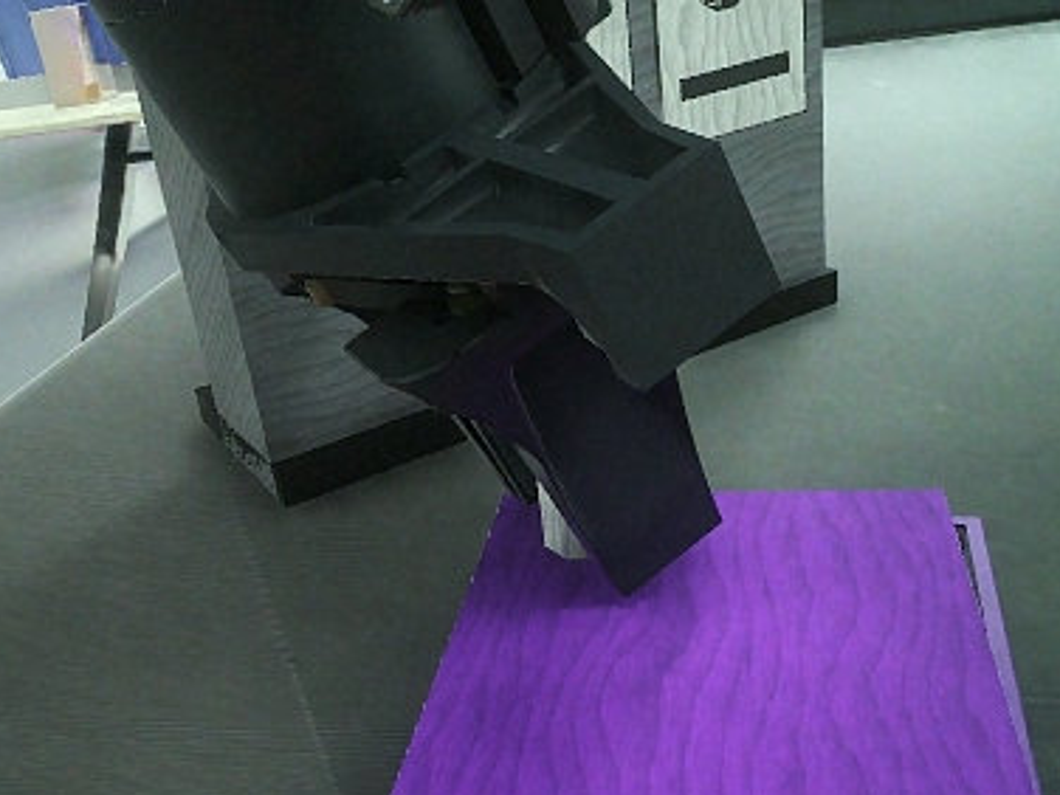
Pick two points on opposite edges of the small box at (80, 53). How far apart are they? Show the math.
Actual size ≈ 7.6 cm
Edge pixels: (42, 64), (103, 47)
Size in the image = √((103 - 42)² + (64 - 47)²) = 63 px
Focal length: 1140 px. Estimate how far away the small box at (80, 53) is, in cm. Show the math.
Distance = focal length · actual size / size in the image = 1140 · 7.6 / 63 = 137.5 cm
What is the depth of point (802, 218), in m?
0.399
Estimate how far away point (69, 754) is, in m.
0.245
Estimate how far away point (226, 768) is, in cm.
23.3
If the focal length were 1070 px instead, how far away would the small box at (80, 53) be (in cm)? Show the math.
Distance = focal length · actual size / size in the image = 1070 · 7.6 / 63 = 129.1 cm
